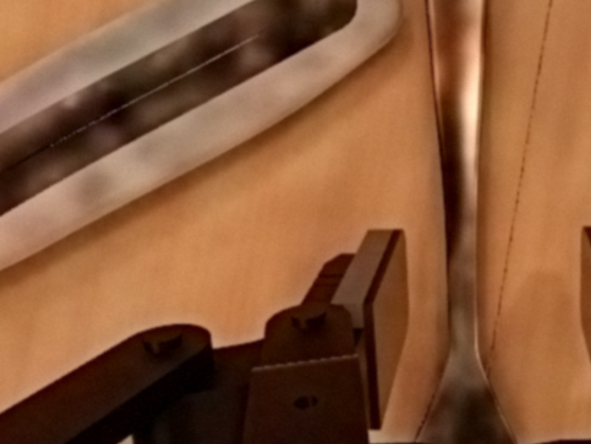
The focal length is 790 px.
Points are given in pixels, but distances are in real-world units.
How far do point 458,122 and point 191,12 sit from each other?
0.06m

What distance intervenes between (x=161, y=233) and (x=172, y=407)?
0.280ft

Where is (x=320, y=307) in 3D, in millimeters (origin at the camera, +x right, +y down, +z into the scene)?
(4, 12, 118)

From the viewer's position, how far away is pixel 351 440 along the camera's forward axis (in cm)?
8.0

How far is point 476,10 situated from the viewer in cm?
17.4

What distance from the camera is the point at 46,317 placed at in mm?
201

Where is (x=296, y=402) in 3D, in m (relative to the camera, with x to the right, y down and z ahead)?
(0.001, 0.019, 0.089)

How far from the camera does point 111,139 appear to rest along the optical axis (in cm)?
17.9

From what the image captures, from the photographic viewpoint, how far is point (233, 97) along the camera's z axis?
0.18 metres

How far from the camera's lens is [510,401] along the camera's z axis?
0.579ft

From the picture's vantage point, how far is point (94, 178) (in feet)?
0.59

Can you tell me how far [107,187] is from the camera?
18.1cm

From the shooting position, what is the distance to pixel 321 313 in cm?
11.6

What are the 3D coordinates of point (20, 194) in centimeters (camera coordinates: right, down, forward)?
(-5.3, -0.6, 18.2)
